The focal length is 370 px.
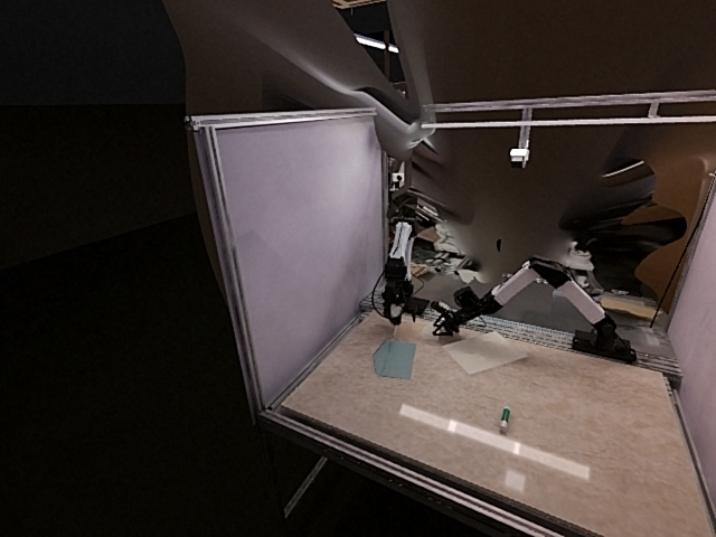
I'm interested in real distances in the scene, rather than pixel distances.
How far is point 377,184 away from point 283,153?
2.340ft

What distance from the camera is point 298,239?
130.3cm

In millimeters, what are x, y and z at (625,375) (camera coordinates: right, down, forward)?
(919, 367, 1267)

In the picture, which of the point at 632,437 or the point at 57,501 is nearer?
the point at 632,437

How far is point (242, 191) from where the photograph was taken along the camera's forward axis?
1038 mm

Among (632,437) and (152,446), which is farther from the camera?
(152,446)

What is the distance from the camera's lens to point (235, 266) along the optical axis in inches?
40.24

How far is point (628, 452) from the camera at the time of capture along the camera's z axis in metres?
0.992

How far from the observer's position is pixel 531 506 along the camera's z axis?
87.1cm

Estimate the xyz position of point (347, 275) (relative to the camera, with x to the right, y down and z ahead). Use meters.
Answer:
(-0.048, 0.033, 1.670)

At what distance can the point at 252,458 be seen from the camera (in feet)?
6.283

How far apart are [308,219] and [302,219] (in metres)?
0.034

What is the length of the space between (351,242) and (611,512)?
1.220 meters

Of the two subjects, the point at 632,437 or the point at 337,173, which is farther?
the point at 337,173

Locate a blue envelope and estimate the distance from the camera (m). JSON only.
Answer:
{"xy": [391, 356], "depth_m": 1.414}

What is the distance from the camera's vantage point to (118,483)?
1.812 meters

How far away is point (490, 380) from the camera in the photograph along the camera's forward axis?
127.0 cm

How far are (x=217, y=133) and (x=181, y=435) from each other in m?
1.822

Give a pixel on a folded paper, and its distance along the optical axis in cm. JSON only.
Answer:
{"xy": [483, 357], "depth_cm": 138.6}
